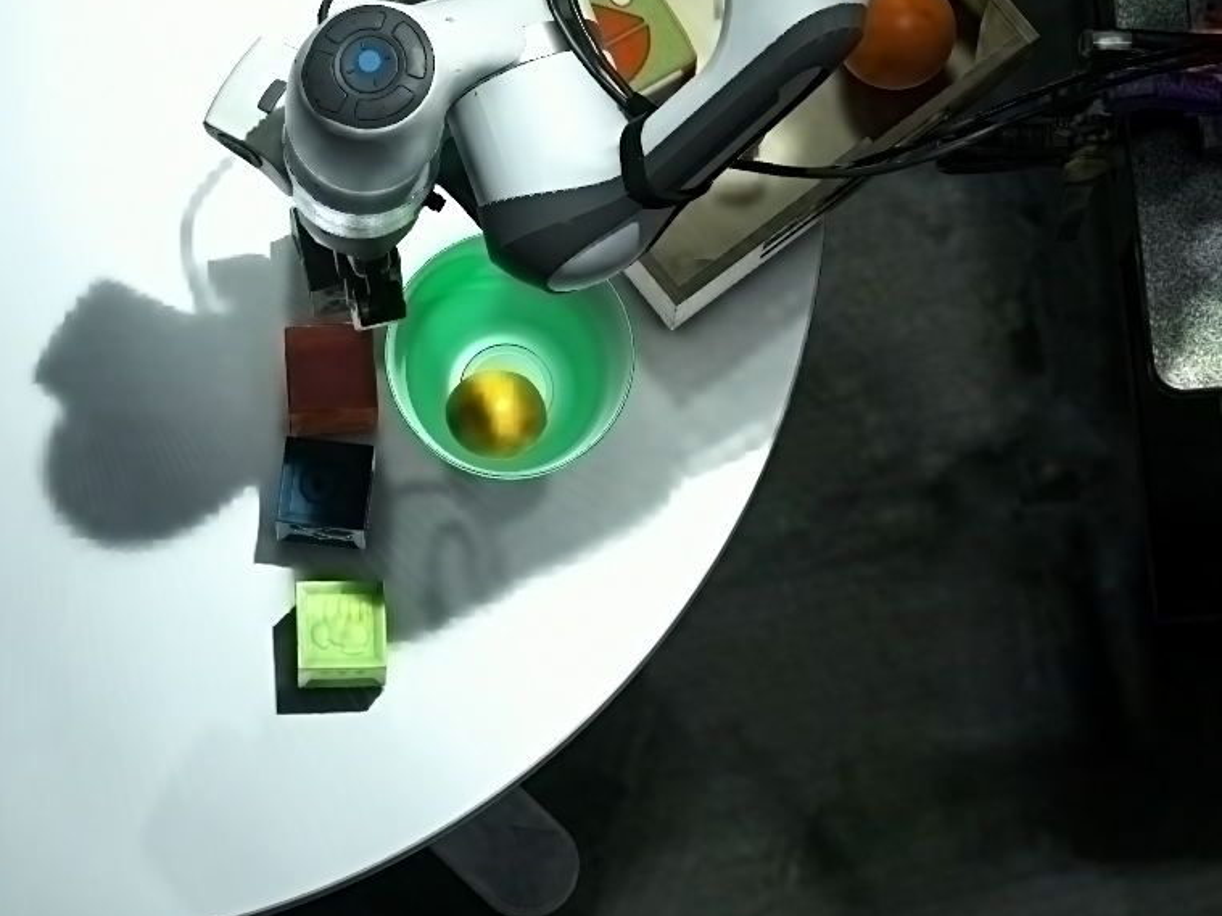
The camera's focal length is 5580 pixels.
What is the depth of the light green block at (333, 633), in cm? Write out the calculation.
True span: about 5.4 cm
Edges: (296, 635), (386, 632)
Apparent span = sqrt((386 - 296)^2 + (635 - 632)^2) = 90 px
Distance = focal length * true span / apparent span = 5580 * 5.4 / 90 = 334.8 cm
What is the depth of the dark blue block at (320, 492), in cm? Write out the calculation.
True span: about 5.4 cm
Edges: (280, 488), (370, 498)
Apparent span = sqrt((370 - 280)^2 + (498 - 488)^2) = 91 px
Distance = focal length * true span / apparent span = 5580 * 5.4 / 91 = 331.1 cm
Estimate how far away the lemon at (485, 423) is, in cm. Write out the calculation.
True span: about 5.7 cm
Edges: (462, 447), (529, 380)
Apparent span = sqrt((529 - 462)^2 + (447 - 380)^2) = 95 px
Distance = focal length * true span / apparent span = 5580 * 5.7 / 95 = 334.8 cm
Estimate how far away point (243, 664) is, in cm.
339.8
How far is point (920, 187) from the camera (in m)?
4.211
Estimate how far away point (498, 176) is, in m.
3.006
